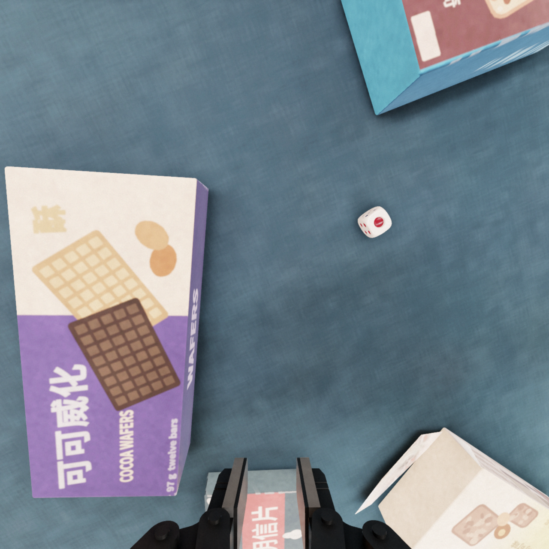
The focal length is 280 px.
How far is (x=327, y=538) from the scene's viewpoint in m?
0.101

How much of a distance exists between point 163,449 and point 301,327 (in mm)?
129

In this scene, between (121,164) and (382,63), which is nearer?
(382,63)

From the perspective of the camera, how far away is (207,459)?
0.245m

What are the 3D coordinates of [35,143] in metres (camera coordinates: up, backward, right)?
(0.089, -0.189, -0.163)

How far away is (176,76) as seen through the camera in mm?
189

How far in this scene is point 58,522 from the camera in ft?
0.798

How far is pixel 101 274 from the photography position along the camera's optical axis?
0.162m

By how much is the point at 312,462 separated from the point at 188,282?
0.209 meters

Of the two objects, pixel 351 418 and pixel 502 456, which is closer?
pixel 351 418

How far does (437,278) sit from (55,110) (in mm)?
310

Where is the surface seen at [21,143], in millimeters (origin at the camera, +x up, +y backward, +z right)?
(89, -188, -172)

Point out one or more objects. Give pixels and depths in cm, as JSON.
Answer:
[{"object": "white die", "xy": [379, 217], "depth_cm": 20.2}]

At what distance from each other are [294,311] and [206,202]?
10.9 centimetres

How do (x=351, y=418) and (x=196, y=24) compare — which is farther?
(x=351, y=418)

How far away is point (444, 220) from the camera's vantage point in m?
0.224

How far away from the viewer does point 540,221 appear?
23.1 centimetres

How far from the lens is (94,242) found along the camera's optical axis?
15.8 centimetres
